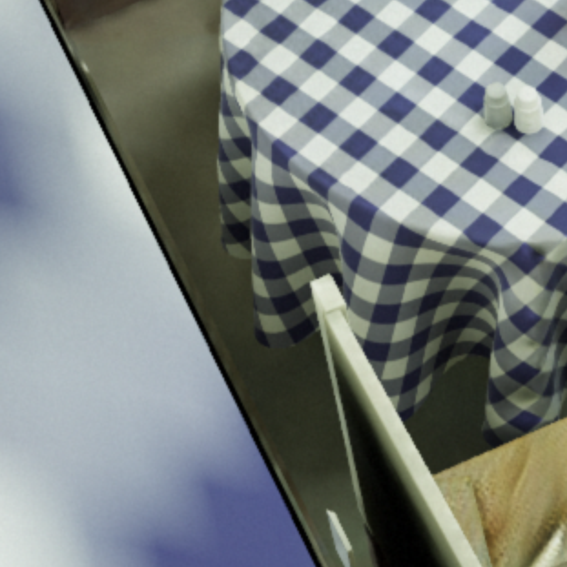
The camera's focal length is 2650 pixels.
pixel (341,110) camera range: 3.96 m.
measured depth of pixel (190,292): 4.59 m.
pixel (381,332) camera depth: 4.03 m.
